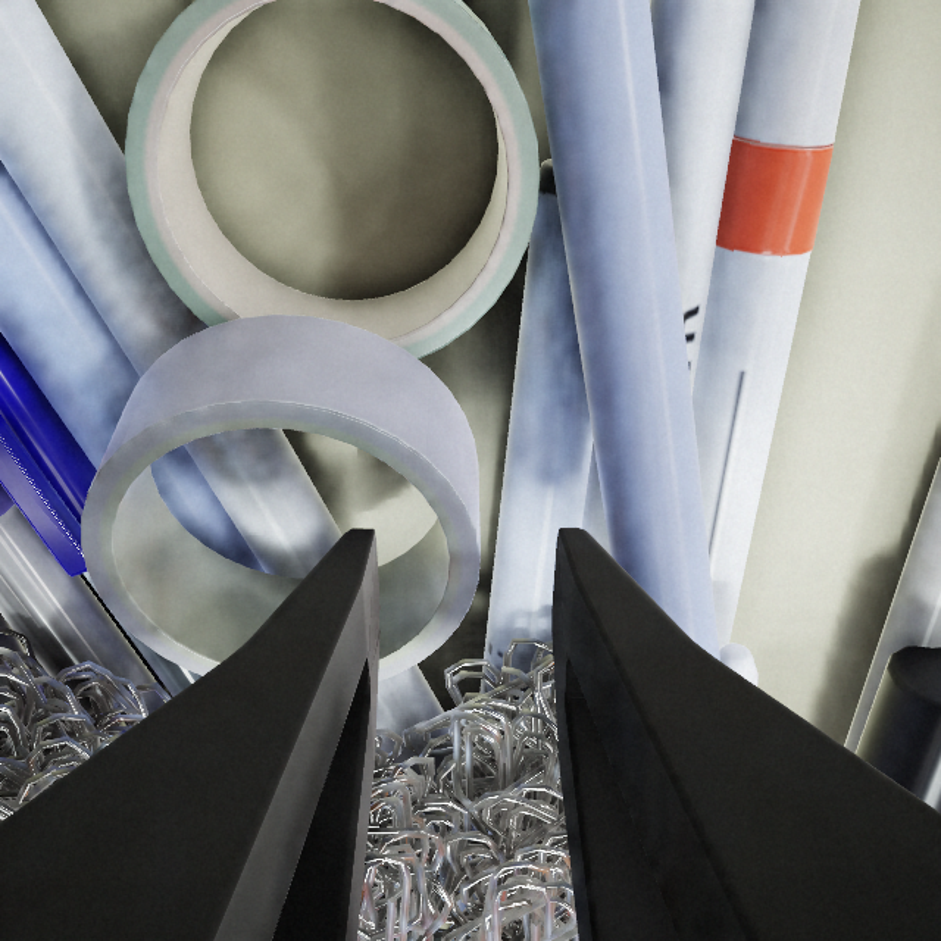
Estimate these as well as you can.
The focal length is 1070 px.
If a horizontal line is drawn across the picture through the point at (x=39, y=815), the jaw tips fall above it.
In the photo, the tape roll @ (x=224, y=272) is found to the left of the gripper.
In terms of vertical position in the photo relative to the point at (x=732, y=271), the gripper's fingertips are further down.
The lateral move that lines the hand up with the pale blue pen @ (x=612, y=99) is 15 mm to the right.
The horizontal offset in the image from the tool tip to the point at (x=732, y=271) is 31 mm to the right.
